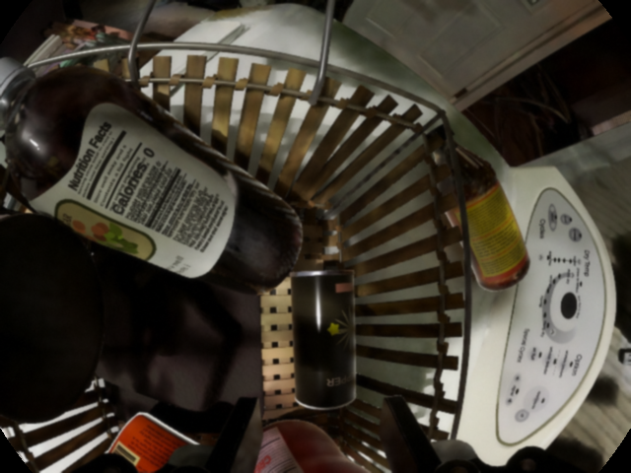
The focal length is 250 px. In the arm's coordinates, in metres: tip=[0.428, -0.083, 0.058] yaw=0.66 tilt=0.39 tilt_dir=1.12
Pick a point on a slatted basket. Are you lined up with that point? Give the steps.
Slatted basket: at (313, 180)
Going straight down, the gripper lands at: (274, 352)
Gap right in the picture ~ 0.019 m
Gap up in the picture ~ 0.116 m
Picture right, in the arm's axes = (cos(yaw), sin(yaw)) = (cos(0.66), sin(0.66)) = (0.790, 0.613)
Picture up, in the arm's axes = (-sin(yaw), cos(yaw)) = (-0.613, 0.790)
Move = gap right * picture right + gap up * picture up = 0.019 * (0.790, 0.613) + 0.116 * (-0.613, 0.790) = (-0.056, 0.103) m
Target = tip + move = (0.428, -0.083) + (-0.056, 0.103) = (0.372, 0.020) m
Length of the move = sqrt((-0.056)**2 + 0.103**2) = 0.117 m
Lined up (within 0.02 m)? 0.117 >= 0.02, so no
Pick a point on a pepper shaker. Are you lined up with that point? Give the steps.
Pepper shaker: at (334, 349)
Going straight down, the gripper lands at: (274, 352)
Gap right in the picture ~ 0.028 m
Gap up in the picture ~ 0.011 m
Picture right, in the arm's axes = (cos(yaw), sin(yaw)) = (cos(0.66), sin(0.66)) = (0.790, 0.613)
Picture up, in the arm's axes = (-sin(yaw), cos(yaw)) = (-0.613, 0.790)
Move = gap right * picture right + gap up * picture up = 0.028 * (0.790, 0.613) + 0.011 * (-0.613, 0.790) = (0.015, 0.026) m
Target = tip + move = (0.428, -0.083) + (0.015, 0.026) = (0.443, -0.057) m
Length of the move = sqrt(0.015**2 + 0.026**2) = 0.030 m
Lined up (within 0.02 m)? 0.030 >= 0.02, so no
